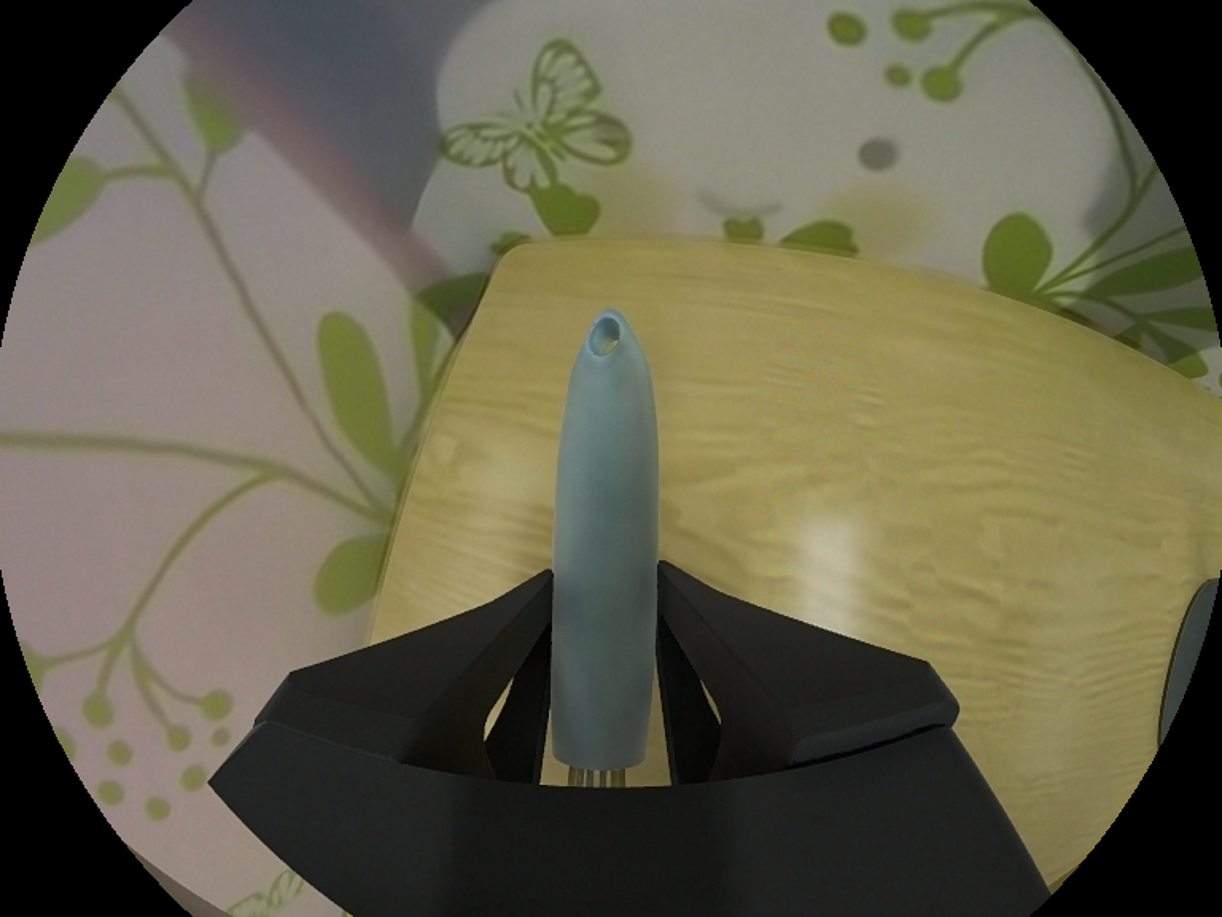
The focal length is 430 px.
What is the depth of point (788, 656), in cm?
3.9
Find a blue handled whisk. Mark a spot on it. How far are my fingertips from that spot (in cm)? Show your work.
Where the fingertips would meet: pixel (605, 587), depth ≈ 10.6 cm
Blue handled whisk: pixel (605, 701), depth ≈ 7.9 cm
Forward = object depth - fingertip depth = 7.9 - 10.6 = -2.7 cm
Right of the fingertips ≈ 0.0 cm
Down from the fingertips ≈ 1.8 cm
Straight-line distance = sqrt(forward^2 + right^2 + down^2) = sqrt((-2.7)^2 + 0.0^2 + 1.8^2) = 3.2 cm
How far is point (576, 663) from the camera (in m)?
0.084
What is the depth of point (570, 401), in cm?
11.4
